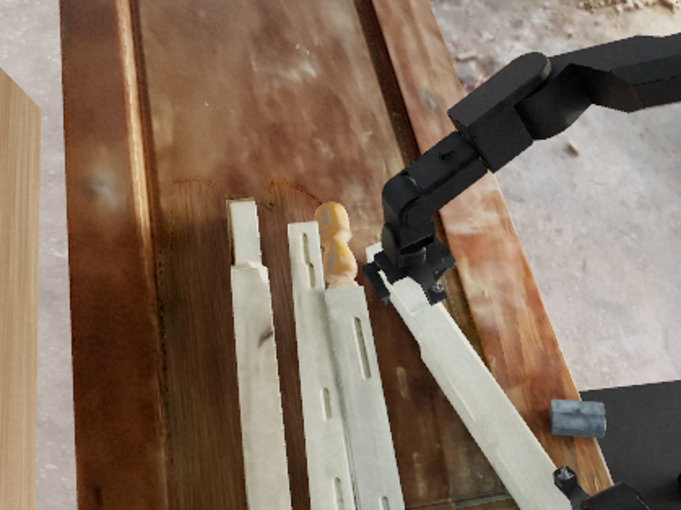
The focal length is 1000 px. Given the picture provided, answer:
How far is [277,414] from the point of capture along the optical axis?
1.611 metres

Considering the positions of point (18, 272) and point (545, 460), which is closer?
point (545, 460)

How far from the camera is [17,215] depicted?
2820 mm

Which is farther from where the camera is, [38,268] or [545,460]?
[38,268]

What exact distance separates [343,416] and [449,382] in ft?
0.599

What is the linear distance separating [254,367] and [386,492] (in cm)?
30.8

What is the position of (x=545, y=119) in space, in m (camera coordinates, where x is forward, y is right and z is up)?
(1.542, 0.310, 0.206)

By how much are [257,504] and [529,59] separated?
0.794 meters

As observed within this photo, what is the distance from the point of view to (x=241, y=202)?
190.4 centimetres

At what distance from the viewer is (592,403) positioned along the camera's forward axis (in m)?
1.649

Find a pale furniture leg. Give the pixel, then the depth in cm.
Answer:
(322,369), 166.3 cm

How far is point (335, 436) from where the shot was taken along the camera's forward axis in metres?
1.585

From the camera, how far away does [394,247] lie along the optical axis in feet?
5.297

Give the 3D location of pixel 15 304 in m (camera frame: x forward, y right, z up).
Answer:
(2.642, -0.870, -0.133)

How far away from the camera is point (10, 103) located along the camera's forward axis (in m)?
3.027

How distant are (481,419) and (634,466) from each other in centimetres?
72.6

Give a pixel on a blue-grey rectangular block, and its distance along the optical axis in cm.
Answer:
[576,419], 163.3 cm

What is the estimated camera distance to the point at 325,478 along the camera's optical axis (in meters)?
1.541

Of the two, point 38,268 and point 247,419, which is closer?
point 247,419
